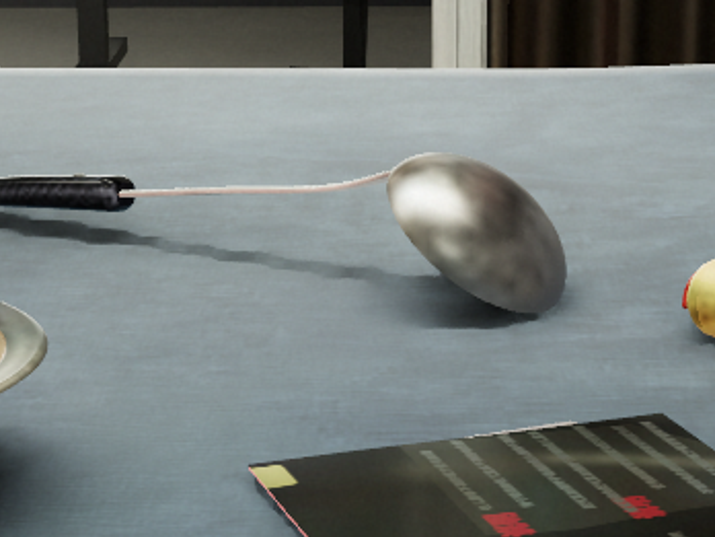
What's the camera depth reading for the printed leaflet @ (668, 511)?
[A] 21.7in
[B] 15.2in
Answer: [A]
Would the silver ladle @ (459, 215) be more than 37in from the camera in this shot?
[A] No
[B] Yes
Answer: [A]
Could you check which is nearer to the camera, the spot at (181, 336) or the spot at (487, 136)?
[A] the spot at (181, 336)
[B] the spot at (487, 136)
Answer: [A]
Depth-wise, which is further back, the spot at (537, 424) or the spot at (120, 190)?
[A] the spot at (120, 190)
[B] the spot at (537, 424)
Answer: [A]
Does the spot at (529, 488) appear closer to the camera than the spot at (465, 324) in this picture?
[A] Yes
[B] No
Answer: [A]
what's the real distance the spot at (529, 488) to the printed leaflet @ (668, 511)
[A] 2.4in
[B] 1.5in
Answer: [B]
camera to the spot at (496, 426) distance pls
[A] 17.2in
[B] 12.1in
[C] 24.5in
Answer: [C]
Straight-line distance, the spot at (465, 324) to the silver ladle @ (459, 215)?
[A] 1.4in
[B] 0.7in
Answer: [A]
